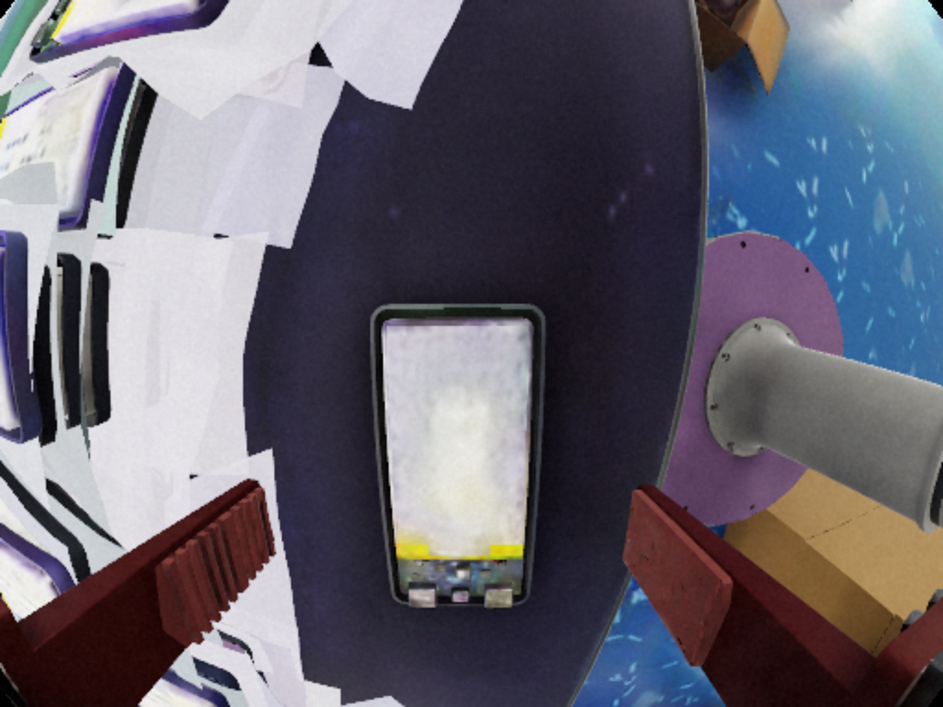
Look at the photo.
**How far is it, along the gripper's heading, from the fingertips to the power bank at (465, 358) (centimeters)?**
5.5cm

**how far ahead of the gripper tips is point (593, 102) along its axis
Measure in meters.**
0.061m

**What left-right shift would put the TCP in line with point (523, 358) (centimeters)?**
right: 2.6cm

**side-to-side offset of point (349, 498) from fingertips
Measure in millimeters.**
left: 48mm

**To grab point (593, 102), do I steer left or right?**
right

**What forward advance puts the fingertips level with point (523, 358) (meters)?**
0.055m

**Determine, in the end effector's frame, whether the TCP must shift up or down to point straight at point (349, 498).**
down

